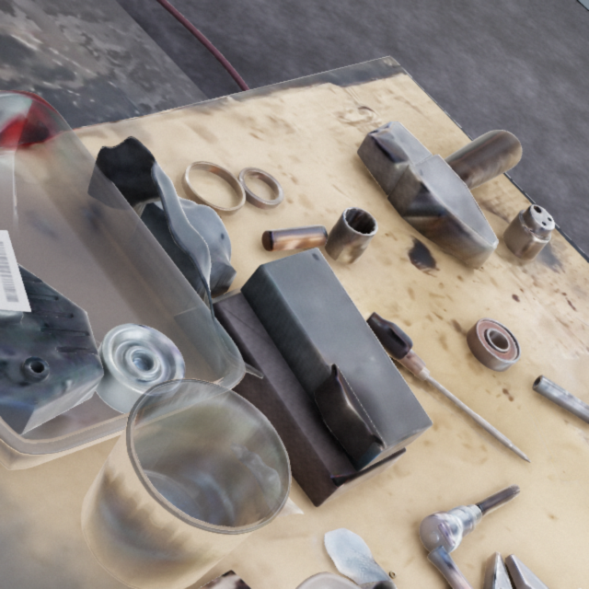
| the metal cylinder seen at [525, 224] grasp width | 44 millimeters |
| closer: the metal cylinder seen at [525, 224] or the silver adjustable wrench seen at [500, 574] | the silver adjustable wrench |
| which farther the hammer vs the pale flat scrap | the hammer |
